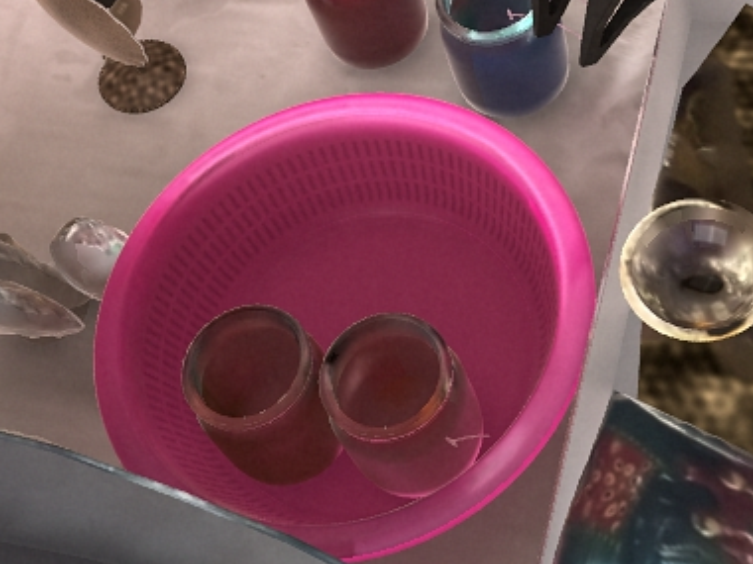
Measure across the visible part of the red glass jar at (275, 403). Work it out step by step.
Real size ≈ 11.7 cm
Edge pixels: (205, 326), (330, 464)
Size in the image = √((330 − 205)² + (464 − 326)²) = 186 px
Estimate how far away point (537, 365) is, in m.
0.858
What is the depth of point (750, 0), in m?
0.960
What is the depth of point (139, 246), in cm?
87.1
